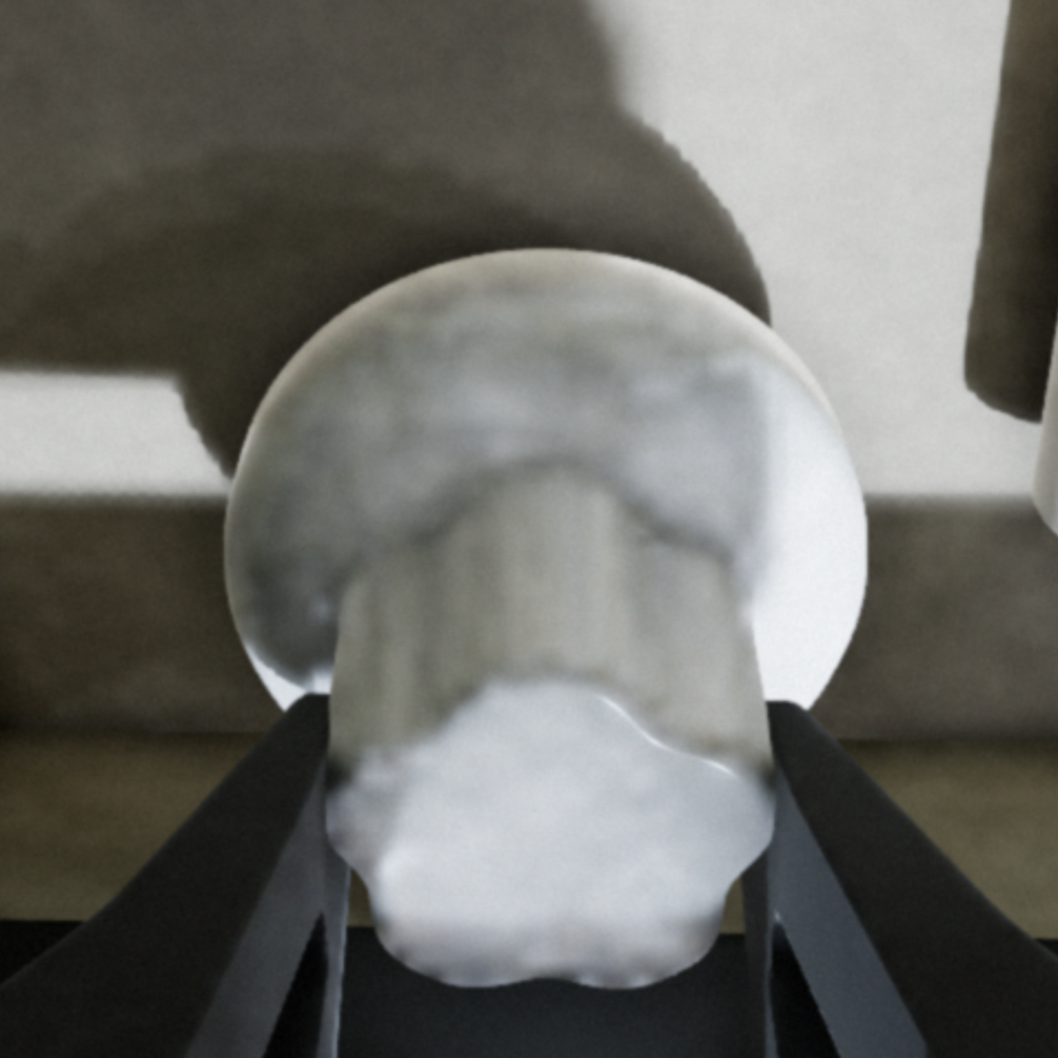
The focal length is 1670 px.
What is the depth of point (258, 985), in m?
0.083
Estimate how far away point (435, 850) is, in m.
0.104
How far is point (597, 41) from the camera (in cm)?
13.1
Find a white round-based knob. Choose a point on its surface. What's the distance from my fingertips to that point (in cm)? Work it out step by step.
Where the fingertips would meet: pixel (547, 765), depth ≈ 11.7 cm
White round-based knob: pixel (644, 540), depth ≈ 11.4 cm
Ahead = object depth − fingertip depth = 11.4 − 11.7 = -0.3 cm
Right of the fingertips ≈ 0.7 cm
Down from the fingertips ≈ -1.6 cm
Straight-line distance = √(ahead² + right² + down²) = √((-0.3)² + 0.7² + (-1.6)²) = 1.8 cm
